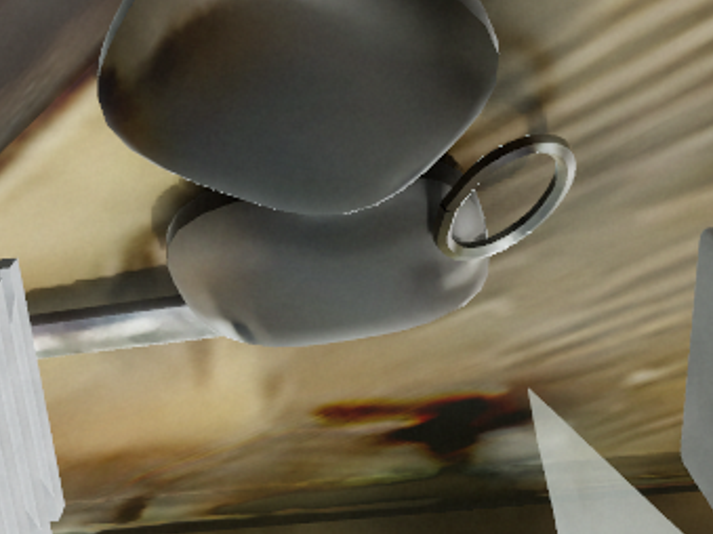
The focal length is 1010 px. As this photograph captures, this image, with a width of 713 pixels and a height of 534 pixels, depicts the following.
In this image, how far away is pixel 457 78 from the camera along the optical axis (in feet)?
0.258

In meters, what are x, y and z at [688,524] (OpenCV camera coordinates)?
(0.059, 0.046, 0.182)

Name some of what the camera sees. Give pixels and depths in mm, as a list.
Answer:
- black keys (287, 122): 80 mm

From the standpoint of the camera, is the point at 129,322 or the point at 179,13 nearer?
the point at 179,13

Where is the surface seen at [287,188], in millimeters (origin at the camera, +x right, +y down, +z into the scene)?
(-6, -7, 87)

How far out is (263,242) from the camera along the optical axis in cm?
9.8

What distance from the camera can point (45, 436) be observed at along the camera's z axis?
7.1 cm

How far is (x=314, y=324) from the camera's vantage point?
10.9 cm

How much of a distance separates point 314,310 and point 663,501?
0.108 meters

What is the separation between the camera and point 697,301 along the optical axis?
0.070 m

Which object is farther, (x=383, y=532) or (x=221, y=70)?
(x=383, y=532)

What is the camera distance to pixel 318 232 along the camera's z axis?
0.097 metres

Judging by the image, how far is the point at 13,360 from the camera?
6.5 centimetres

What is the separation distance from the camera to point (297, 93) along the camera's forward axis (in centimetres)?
7.8

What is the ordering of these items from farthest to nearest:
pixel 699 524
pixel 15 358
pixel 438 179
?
pixel 699 524
pixel 438 179
pixel 15 358

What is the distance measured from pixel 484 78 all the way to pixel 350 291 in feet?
0.104
